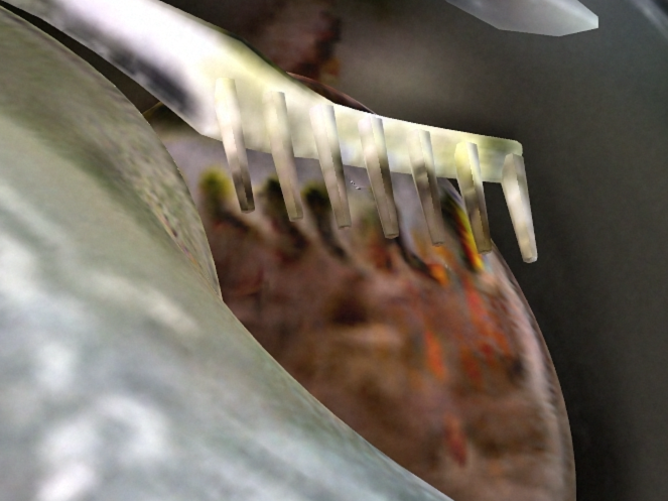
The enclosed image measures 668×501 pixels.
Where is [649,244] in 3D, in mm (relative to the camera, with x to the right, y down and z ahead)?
(63, -1, 326)

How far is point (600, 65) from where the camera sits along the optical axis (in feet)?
1.053

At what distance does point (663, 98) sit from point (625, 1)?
2.0cm

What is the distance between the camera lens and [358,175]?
0.339 meters

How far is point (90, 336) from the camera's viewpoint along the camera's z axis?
0.850 feet

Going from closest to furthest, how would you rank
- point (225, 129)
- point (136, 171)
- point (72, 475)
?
point (72, 475), point (136, 171), point (225, 129)

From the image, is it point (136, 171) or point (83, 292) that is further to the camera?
point (136, 171)

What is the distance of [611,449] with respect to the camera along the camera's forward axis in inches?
13.63

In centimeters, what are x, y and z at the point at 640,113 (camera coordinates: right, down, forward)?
(6.0, -2.7, 31.8)

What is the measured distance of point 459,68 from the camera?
0.347 metres

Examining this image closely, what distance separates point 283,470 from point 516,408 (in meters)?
0.071

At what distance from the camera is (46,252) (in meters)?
0.263

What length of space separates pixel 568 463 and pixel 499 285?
38 millimetres

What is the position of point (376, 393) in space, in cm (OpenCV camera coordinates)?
(0.8, 2.7, 30.9)

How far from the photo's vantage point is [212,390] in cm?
25.7

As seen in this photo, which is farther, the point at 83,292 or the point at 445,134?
the point at 445,134

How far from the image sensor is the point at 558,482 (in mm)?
301

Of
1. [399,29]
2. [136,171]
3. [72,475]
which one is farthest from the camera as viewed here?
[399,29]

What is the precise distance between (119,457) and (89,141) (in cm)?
6.9

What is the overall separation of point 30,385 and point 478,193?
109 mm

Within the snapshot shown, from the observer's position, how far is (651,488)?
325 millimetres

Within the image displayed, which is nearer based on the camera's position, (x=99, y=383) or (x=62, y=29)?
(x=99, y=383)
